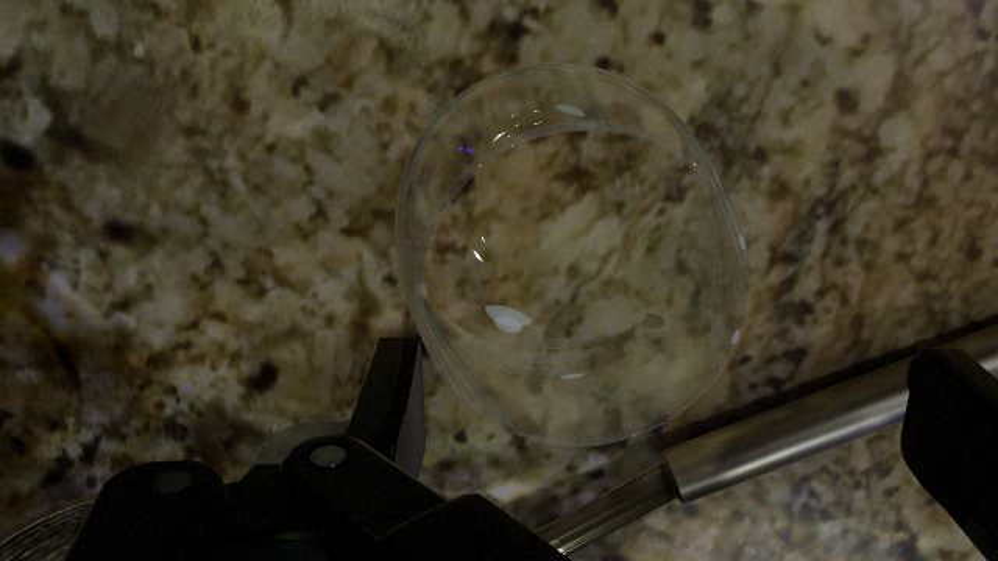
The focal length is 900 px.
The width of the drinking glass at pixel (521, 246) is 6.5 centimeters.
